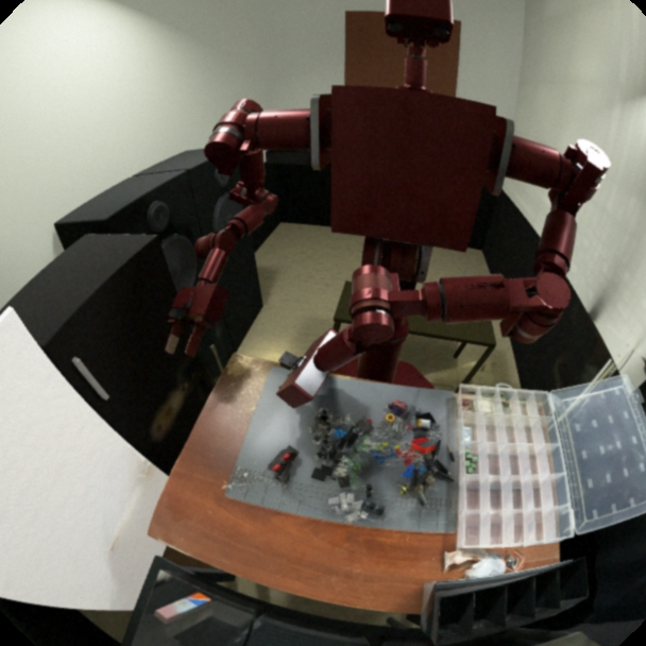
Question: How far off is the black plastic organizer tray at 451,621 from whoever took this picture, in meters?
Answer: About 0.284 meters

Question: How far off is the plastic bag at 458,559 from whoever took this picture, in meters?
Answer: About 0.356 meters

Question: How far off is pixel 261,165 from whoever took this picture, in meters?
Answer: About 0.743 meters

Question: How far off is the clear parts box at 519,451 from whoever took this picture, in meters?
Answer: About 0.499 meters

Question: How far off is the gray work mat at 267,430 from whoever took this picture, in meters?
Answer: About 0.570 meters

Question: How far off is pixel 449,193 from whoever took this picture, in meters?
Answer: About 0.489 meters

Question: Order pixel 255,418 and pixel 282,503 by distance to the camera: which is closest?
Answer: Pixel 282,503

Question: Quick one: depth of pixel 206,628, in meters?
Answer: About 0.314 meters

